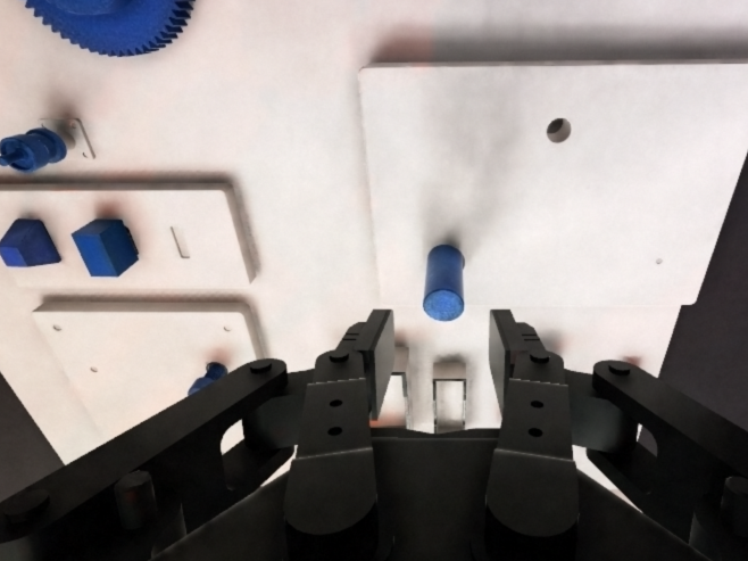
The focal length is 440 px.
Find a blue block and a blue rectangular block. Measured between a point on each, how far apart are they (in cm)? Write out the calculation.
Blue block: pixel (30, 250), depth: about 19.4 cm
Blue rectangular block: pixel (97, 249), depth: about 18.8 cm
Offset across the image: about 3.4 cm
Depth offset = 19.4 - 18.8 = 0.6 cm
Total distance = sqrt(offset across the image^2 + depth offset^2) = sqrt(3.4^2 + 0.6^2) = 3.5 cm
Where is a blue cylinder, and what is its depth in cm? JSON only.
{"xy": [443, 300], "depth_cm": 16.7}
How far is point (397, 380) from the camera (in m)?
0.256
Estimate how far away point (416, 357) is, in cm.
24.7
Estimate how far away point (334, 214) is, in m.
0.204
